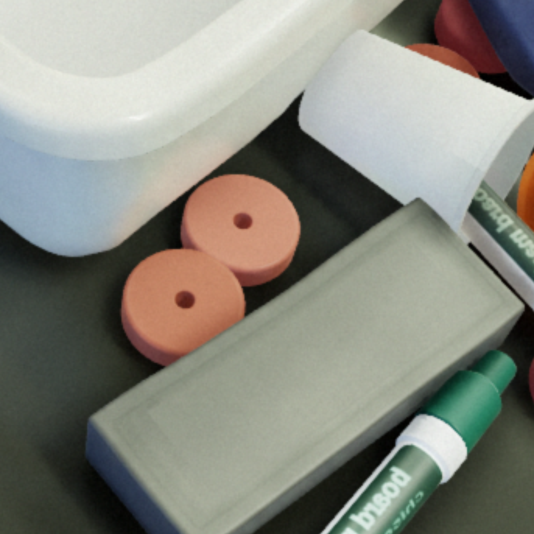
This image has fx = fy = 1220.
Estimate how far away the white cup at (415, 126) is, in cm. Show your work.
Real span ≈ 4.3 cm
Opposite edges: (378, 186), (452, 68)
Apparent span = √((452 - 378)² + (186 - 68)²) = 139 px
Depth = focal length · real span / apparent span = 1220 · 4.3 / 139 = 37.7 cm
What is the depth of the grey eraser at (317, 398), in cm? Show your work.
Real span ≈ 5.1 cm
Opposite edges: (252, 312), (359, 452)
Apparent span = √((359 - 252)² + (452 - 312)²) = 176 px
Depth = focal length · real span / apparent span = 1220 · 5.1 / 176 = 35.4 cm
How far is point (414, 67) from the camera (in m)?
0.377
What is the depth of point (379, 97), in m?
0.375
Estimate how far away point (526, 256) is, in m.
0.374
